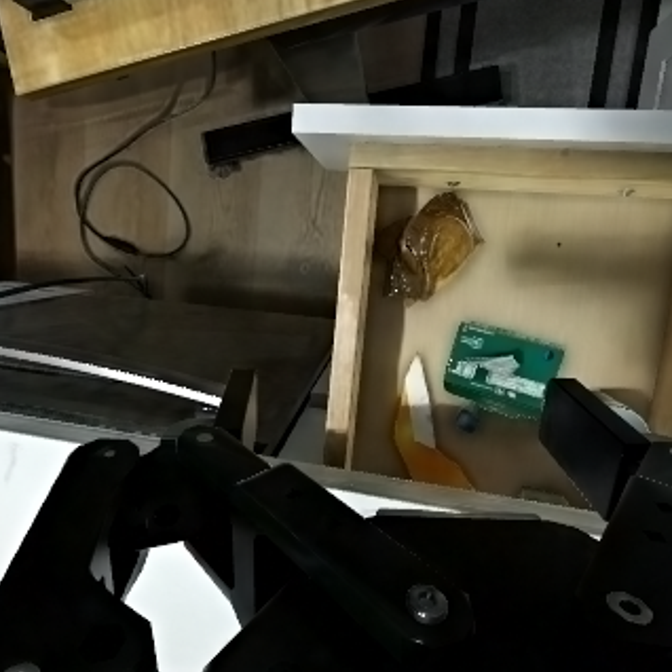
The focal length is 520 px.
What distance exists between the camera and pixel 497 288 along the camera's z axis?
48.2 cm

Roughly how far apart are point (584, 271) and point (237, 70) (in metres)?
0.99

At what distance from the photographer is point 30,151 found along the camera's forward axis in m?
1.24

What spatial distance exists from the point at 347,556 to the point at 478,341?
0.42m

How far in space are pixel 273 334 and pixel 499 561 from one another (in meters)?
0.82

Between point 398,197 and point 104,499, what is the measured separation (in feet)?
1.41

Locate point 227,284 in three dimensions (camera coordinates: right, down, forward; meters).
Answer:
(-0.282, -0.132, 1.250)

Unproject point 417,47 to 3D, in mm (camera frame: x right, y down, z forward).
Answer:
(162, -623, 1111)

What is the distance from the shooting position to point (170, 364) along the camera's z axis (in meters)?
0.64

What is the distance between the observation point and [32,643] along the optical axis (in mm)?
63

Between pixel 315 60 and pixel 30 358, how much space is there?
465 millimetres

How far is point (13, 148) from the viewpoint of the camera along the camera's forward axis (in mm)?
1246

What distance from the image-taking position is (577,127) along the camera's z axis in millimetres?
333

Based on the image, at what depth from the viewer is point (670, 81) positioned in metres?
0.89

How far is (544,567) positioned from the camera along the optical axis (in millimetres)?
86

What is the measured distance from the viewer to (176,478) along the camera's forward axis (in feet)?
0.34

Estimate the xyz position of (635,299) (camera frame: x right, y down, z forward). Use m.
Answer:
(0.251, -0.034, 0.473)
